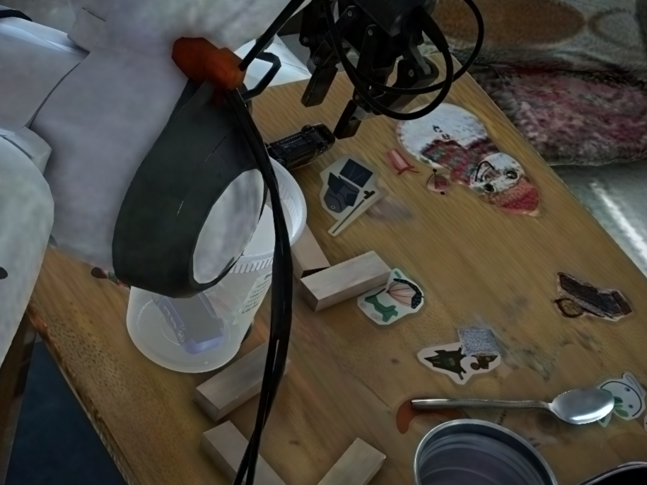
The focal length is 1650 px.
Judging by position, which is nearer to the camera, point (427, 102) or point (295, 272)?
point (295, 272)

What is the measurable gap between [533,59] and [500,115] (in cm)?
91.1

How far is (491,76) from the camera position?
94.03 inches

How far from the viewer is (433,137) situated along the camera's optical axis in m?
1.454

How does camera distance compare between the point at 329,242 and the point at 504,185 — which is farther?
the point at 504,185

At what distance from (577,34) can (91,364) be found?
1.377 meters

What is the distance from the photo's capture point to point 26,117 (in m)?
0.846

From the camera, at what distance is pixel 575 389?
1265mm

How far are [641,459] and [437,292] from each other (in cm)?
20.6

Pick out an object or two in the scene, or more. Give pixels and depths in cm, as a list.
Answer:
- wooden block (373, 268): 129.5 cm
- metal spoon (575, 402): 126.3 cm

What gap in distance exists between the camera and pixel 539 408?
48.94 inches

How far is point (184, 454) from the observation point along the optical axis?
3.732ft

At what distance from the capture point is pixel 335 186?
1375 mm

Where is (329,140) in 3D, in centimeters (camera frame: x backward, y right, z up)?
(-137.8, 0.5, 8.5)

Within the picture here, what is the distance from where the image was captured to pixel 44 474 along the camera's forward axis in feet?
5.750

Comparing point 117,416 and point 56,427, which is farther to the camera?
point 56,427

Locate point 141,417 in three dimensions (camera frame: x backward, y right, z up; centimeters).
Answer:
(-115.1, -12.7, -12.2)

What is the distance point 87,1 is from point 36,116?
7.0cm
